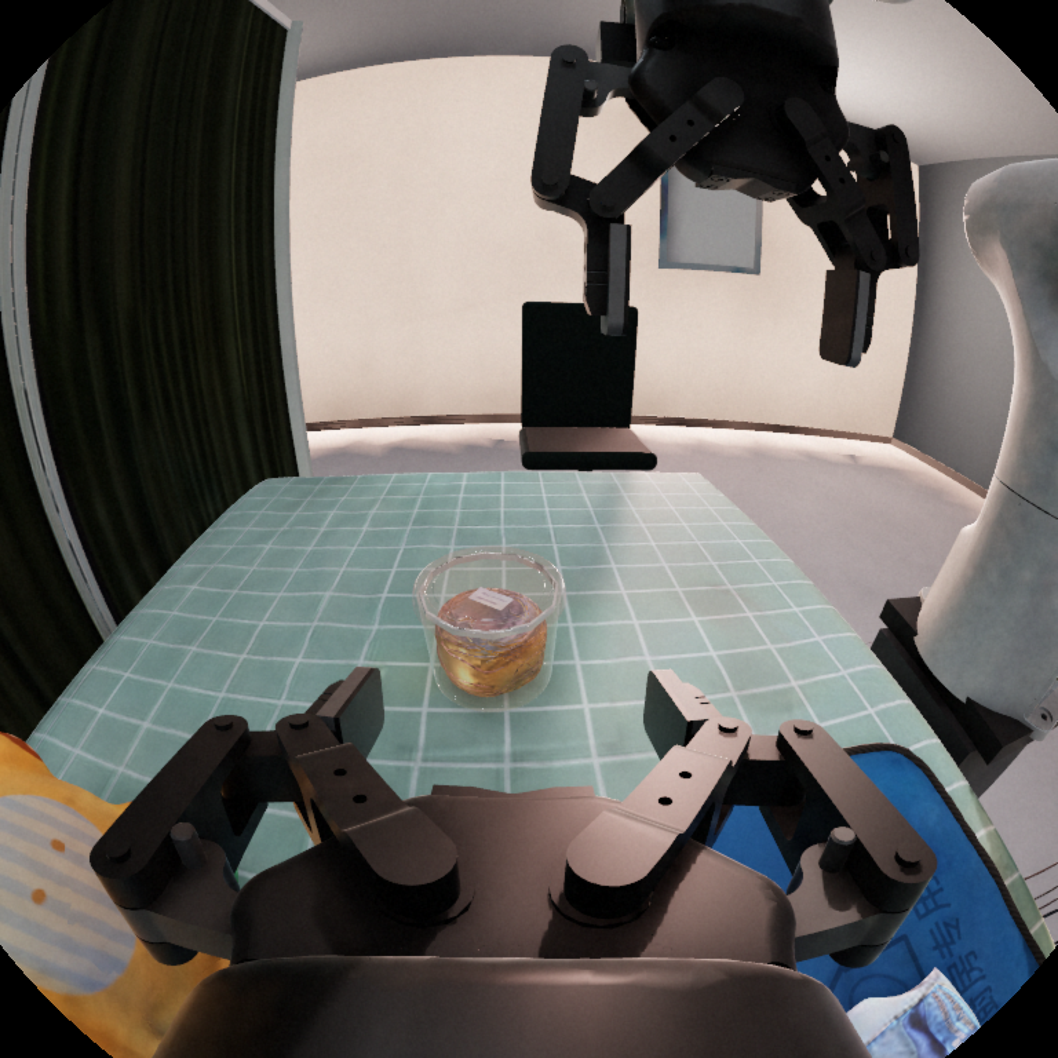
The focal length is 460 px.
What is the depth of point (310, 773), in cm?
6.8
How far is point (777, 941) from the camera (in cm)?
3.7
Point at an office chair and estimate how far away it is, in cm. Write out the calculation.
Location: (597, 401)
Endpoints: (520, 387), (633, 387)
Apparent size = 633 − 520 = 113 px
True size ≈ 41.5 cm
Depth = focal length × true size / apparent size = 460 × 41.5 / 113 = 168.9 cm
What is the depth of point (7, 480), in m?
0.303
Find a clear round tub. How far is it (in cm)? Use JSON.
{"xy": [459, 667], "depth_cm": 23.5}
